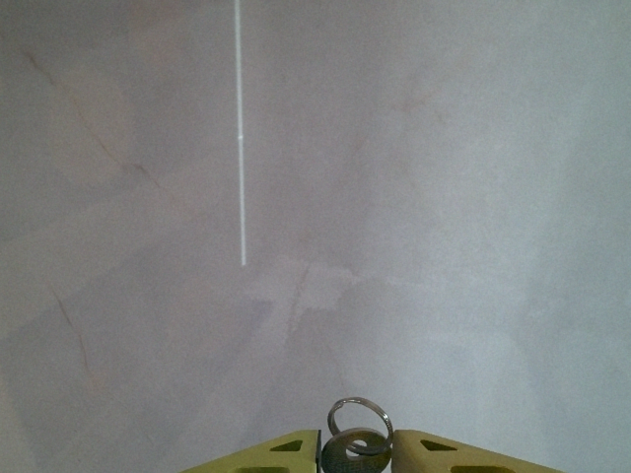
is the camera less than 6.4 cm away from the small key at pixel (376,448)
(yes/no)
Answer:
no
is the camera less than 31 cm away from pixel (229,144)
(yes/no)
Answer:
yes
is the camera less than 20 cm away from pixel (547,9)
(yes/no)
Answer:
yes
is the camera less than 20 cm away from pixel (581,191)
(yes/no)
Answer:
yes
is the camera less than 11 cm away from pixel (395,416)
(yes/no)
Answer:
no
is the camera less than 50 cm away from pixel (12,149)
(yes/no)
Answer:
yes
